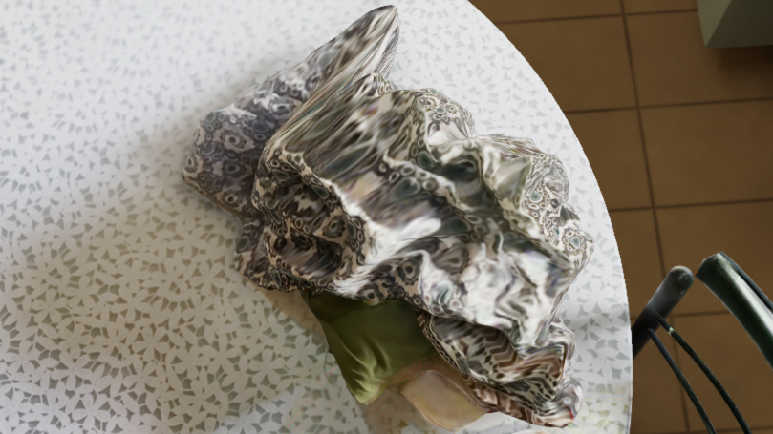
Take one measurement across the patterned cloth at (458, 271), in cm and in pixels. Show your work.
Actual span ≈ 40.9 cm
Edges: (258, 85), (582, 387)
Span in pixels = sqrt((582 - 258)^2 + (387 - 85)^2) = 443 px
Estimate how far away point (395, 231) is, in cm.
67.2
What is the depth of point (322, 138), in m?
0.711
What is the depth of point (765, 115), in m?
1.751
